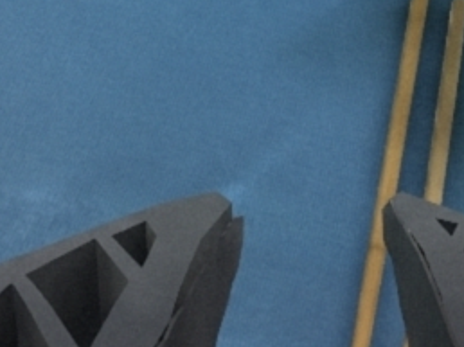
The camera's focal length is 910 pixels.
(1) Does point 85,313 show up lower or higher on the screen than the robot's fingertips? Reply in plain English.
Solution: Point 85,313 is lower in the photo.
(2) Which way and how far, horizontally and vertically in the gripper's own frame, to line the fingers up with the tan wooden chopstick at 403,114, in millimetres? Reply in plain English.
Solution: To line the gripper up with the tan wooden chopstick at 403,114 in its own frame, it should move 33 mm to the right and 77 mm down.
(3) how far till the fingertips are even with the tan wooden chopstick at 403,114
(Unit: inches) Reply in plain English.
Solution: In the pointing direction, the distance still to close between the jaws and the tan wooden chopstick at 403,114 is 9.3 in.
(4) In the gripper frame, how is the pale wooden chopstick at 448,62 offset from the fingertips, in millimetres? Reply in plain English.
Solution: The TCP reaches the pale wooden chopstick at 448,62 after a tool-frame translation of 55 mm to the right, 65 mm down and 267 mm forward.
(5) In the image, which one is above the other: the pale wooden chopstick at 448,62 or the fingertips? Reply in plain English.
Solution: In the image, the pale wooden chopstick at 448,62 is above the fingertips.
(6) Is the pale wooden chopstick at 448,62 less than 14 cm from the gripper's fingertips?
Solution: no
